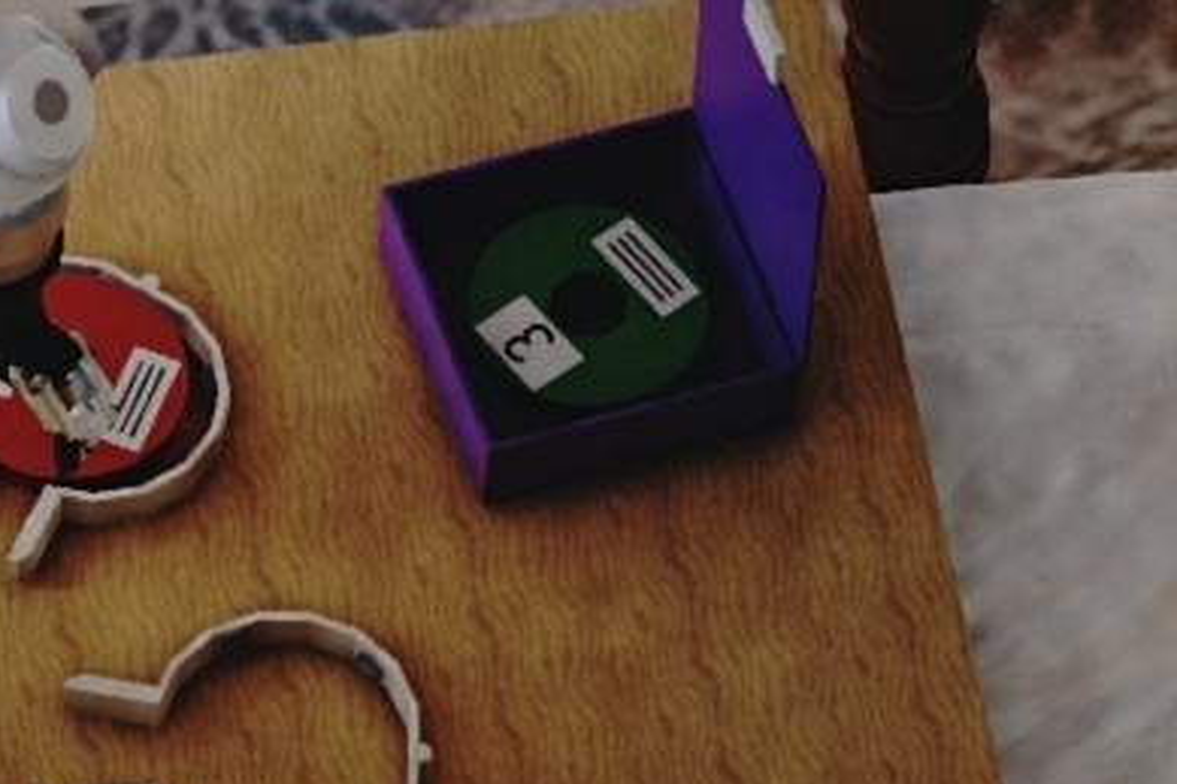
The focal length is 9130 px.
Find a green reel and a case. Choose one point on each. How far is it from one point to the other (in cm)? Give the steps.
Green reel: at (555, 258), depth ≈ 480.0 cm
Case: at (748, 146), depth ≈ 471.7 cm
Gap across the image ≈ 10.9 cm
Depth gap = 480.0 - 471.7 = 8.3 cm
Total distance = √(gap across the image² + depth gap²) = √(10.9² + 8.3²) = 13.7 cm
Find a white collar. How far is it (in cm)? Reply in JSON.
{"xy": [89, 507], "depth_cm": 473.4}
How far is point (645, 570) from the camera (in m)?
4.734
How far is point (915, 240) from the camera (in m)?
4.945
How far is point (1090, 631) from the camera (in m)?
4.800
